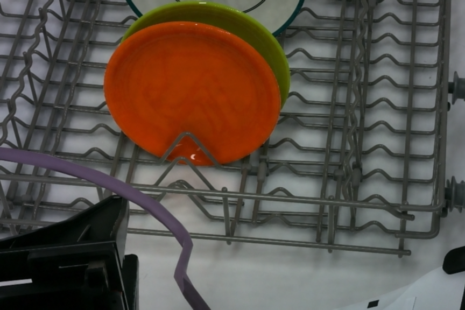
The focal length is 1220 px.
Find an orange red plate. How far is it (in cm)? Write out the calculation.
Pixel: (219, 98)
Edge pixels: (103, 81), (280, 101)
Size in the image = sqrt((280 - 103)^2 + (101 - 81)^2) = 178 px
True size ≈ 15.2 cm
Distance from the camera = focal length * true size / size in the image = 1220 * 15.2 / 178 = 104.2 cm
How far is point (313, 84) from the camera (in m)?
1.165
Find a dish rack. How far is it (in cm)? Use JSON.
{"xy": [449, 193], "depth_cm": 96.0}
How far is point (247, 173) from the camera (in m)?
1.086
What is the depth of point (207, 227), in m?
1.049
